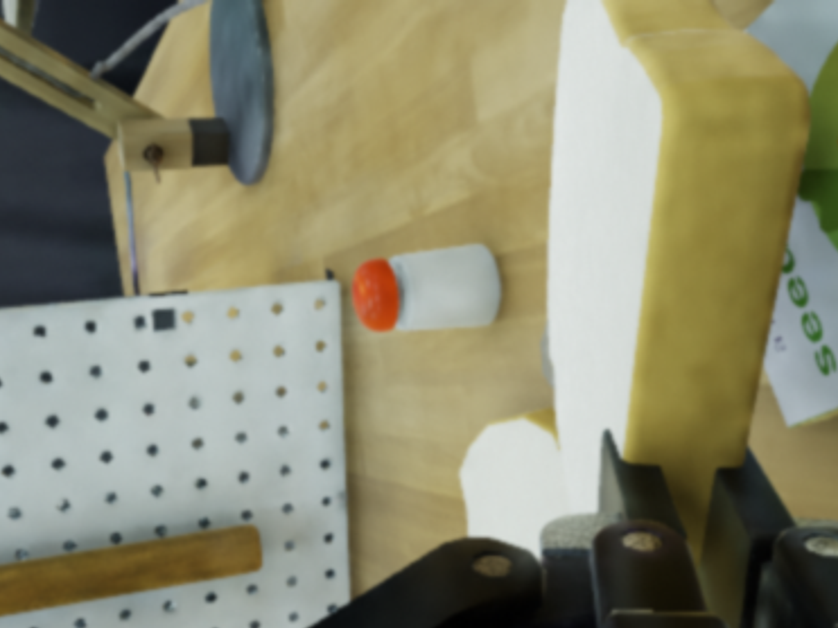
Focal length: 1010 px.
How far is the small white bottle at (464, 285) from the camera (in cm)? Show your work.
Physical size ≈ 4.3 cm
Endpoints: (398, 293), (501, 282)
Size in pixels = √((501 − 398)² + (293 − 282)²) = 104 px
Distance = focal length × physical size ÷ size in pixels = 1010 × 4.3 ÷ 104 = 41.8 cm
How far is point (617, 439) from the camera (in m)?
0.157
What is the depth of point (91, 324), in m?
0.564
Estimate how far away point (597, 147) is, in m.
0.180
